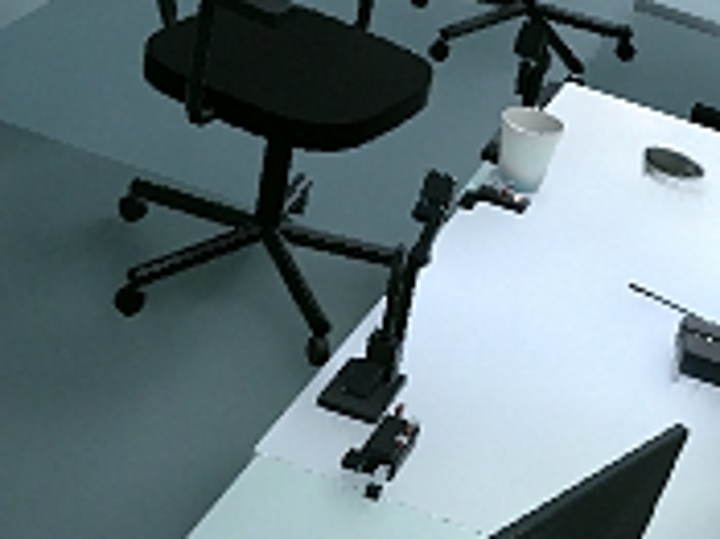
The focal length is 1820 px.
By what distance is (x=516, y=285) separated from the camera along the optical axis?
7.598 feet

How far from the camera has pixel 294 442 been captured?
1.934m

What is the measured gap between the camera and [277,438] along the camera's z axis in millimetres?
1935

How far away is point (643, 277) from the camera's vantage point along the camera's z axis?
2397mm

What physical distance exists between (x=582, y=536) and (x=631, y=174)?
5.187 ft

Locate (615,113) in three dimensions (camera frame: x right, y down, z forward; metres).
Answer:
(0.401, -0.247, 2.861)

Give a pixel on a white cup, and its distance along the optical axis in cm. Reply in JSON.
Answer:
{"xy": [532, 154], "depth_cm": 250.6}

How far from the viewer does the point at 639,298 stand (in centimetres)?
234.5

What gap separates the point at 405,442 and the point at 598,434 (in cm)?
26.9

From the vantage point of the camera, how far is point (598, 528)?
3.798 ft

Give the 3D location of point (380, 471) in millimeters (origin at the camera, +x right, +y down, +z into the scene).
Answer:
(21, 208, 1877)

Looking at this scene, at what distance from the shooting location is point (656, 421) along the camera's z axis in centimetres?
209.0

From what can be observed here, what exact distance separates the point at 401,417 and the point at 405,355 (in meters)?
0.183

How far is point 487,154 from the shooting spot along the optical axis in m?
2.610
